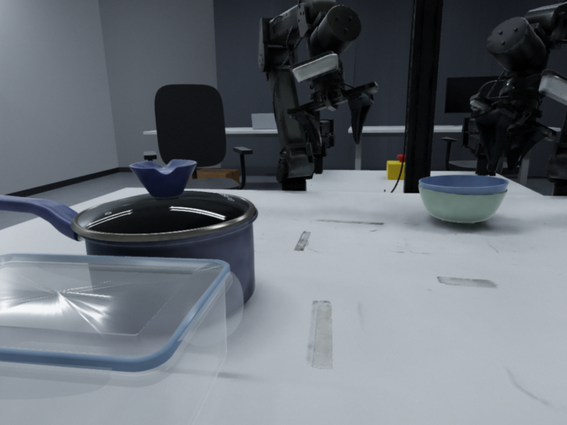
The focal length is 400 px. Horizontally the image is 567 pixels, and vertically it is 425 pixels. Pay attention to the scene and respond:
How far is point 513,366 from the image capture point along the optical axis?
0.29 metres

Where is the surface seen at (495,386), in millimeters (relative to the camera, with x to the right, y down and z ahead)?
(144, 118, 269)

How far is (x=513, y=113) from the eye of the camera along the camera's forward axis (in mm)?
635

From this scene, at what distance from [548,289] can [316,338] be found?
26.0 cm

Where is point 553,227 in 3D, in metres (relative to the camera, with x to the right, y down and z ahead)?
(0.422, 0.023, 0.618)

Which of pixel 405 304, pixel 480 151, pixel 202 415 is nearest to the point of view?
pixel 202 415

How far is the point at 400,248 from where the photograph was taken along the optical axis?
0.54m

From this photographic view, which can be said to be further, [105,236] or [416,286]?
[416,286]

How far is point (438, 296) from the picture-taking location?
39.9 centimetres

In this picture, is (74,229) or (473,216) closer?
(74,229)

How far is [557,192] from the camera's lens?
0.85m

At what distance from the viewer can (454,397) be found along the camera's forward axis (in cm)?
25.9

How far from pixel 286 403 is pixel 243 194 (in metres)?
0.67

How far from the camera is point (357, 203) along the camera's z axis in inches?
31.39

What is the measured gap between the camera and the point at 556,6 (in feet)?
2.08

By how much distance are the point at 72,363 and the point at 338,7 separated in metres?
0.63

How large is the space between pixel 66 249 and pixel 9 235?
5.88 inches
